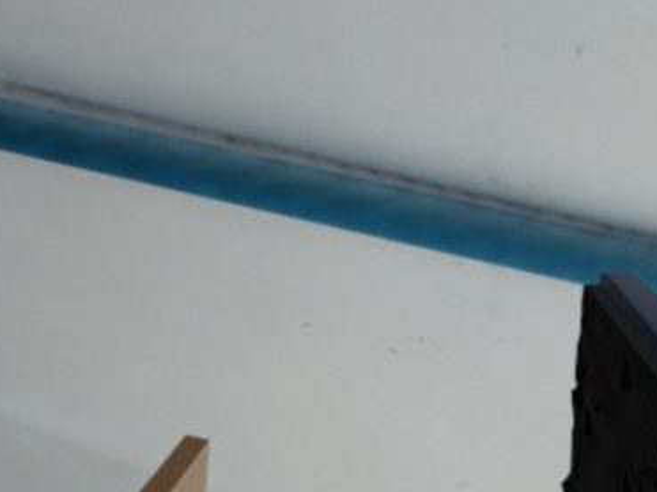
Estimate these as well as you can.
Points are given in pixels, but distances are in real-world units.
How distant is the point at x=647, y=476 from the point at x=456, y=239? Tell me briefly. It's about 48.4 centimetres.
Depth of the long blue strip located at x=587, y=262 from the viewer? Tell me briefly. Close to 60.1 centimetres.
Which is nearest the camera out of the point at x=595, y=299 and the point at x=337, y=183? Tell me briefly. The point at x=595, y=299 is the nearer one.
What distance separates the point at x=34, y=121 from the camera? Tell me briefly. Looks like 64.8 centimetres.
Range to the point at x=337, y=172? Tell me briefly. The camera is 63.0 centimetres from the point at x=337, y=172.
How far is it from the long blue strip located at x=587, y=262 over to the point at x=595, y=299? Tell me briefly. 45.9 centimetres
